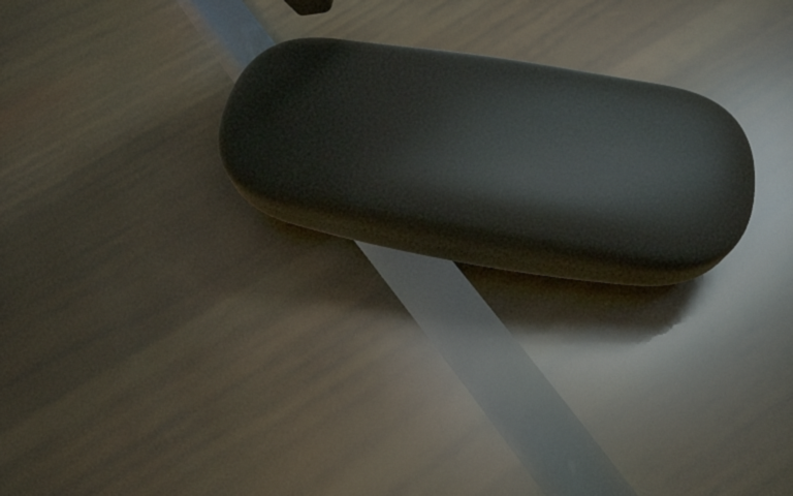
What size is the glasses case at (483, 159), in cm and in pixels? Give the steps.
Actual size ≈ 15.9 cm
Endpoints: (221, 116), (752, 205)
Apparent size = √((752 - 221)² + (205 - 116)²) = 538 px
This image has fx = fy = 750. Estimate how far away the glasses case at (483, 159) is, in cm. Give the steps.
Depth = focal length × actual size / apparent size = 750 × 15.9 / 538 = 22.2 cm
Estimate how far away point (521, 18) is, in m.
0.283
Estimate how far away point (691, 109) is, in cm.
22.4
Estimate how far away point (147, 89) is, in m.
0.281
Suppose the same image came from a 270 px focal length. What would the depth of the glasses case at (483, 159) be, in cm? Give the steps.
Depth = focal length × actual size / apparent size = 270 × 15.9 / 538 = 8.0 cm
